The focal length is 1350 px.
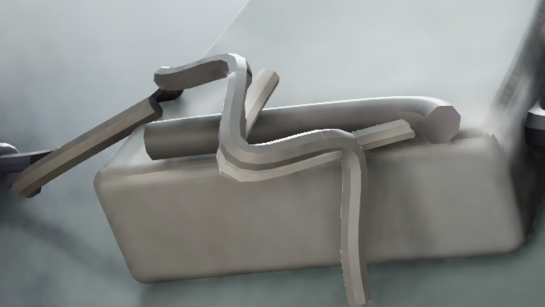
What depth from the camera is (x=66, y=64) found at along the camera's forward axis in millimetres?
522

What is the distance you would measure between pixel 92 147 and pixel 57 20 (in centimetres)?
20.8

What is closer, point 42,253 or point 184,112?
point 184,112

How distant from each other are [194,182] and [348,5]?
88 mm

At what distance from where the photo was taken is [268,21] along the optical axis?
1.329ft

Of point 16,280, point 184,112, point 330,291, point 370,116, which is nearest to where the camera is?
point 370,116

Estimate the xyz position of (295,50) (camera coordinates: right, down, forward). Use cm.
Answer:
(0.7, -2.9, 38.3)

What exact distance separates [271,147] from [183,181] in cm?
5.5

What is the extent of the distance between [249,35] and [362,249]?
0.112 m

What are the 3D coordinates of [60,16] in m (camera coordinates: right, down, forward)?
(-0.089, -0.058, 0.570)

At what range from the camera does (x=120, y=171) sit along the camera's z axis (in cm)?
34.9

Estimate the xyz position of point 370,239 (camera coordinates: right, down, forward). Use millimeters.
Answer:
(25, 21, 338)

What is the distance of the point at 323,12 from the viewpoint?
0.400m

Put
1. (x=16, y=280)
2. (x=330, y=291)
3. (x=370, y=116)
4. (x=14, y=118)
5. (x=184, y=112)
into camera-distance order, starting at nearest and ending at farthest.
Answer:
(x=370, y=116) → (x=330, y=291) → (x=184, y=112) → (x=16, y=280) → (x=14, y=118)

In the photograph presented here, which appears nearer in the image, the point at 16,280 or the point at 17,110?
the point at 16,280

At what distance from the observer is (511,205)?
0.324 meters

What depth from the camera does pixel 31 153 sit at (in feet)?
1.382

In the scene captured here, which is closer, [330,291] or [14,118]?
[330,291]

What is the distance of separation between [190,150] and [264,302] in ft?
0.147

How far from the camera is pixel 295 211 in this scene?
33.9 centimetres

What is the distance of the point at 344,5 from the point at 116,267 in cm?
10.2

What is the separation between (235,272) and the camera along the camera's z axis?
0.355 metres

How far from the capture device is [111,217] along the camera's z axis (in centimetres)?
35.5
